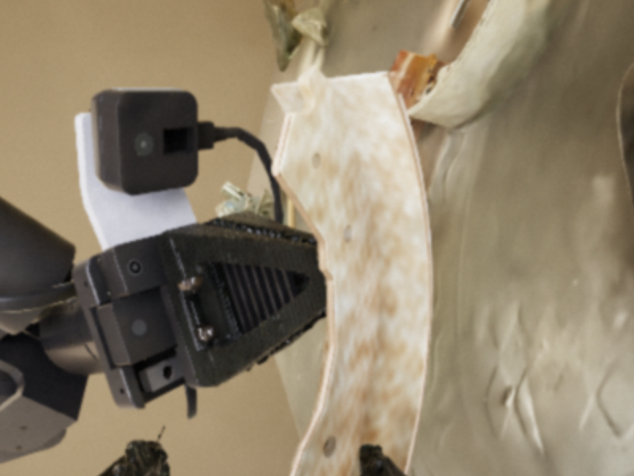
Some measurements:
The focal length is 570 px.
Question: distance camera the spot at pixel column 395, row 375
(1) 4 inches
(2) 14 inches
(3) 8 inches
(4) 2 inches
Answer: 3

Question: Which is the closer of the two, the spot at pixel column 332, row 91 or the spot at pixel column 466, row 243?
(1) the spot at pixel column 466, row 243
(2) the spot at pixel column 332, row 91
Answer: 2

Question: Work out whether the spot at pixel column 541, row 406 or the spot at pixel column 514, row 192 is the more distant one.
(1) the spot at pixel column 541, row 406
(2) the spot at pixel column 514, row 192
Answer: 2

